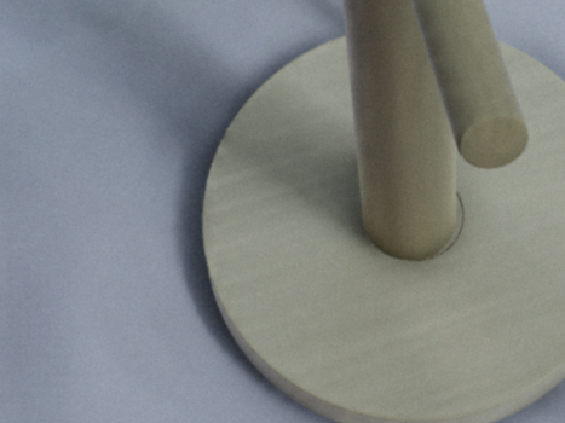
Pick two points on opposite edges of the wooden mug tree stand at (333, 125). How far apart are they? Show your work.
True span ≈ 7.5 cm
Edge pixels: (214, 156), (551, 70)
Span in the image = √((551 - 214)² + (156 - 70)²) = 348 px
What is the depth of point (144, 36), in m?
0.557
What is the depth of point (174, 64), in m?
0.554
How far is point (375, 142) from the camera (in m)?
0.470
